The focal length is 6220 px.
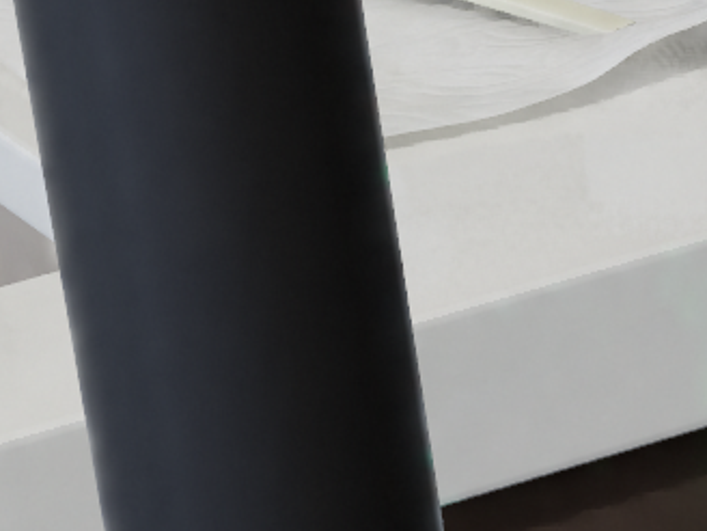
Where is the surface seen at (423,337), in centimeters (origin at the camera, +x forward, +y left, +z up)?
(123.7, -1.4, -1.4)

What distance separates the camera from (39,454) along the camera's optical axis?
3.970ft

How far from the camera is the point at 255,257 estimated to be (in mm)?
567

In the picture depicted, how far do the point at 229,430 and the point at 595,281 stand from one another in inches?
26.76

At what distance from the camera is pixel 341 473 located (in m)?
0.576

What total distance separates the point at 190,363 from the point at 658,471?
70.9cm

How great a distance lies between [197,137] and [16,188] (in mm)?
827

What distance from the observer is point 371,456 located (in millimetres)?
578

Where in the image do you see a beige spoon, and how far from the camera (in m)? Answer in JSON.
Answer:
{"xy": [548, 9], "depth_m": 1.394}

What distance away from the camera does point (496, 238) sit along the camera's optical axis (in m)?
1.273

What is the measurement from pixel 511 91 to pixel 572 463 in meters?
0.120

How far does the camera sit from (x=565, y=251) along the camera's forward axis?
4.132ft

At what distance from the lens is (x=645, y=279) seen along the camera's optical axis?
1.253 m

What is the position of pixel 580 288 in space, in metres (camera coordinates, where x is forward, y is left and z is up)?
(1.248, -0.046, -0.005)

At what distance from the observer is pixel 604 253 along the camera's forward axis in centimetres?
125.5
